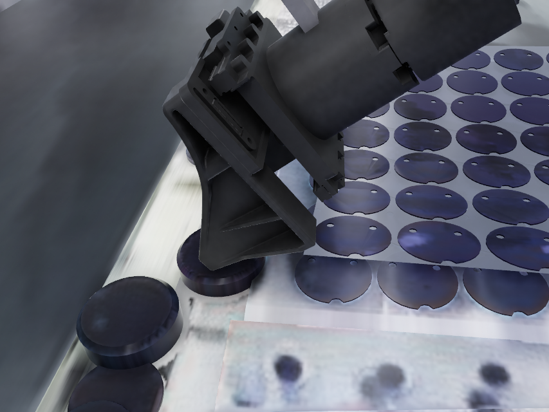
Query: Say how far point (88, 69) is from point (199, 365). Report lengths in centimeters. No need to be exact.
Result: 53
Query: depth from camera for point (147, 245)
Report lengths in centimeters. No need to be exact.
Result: 36
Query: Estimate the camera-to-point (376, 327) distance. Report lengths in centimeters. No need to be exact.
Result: 28
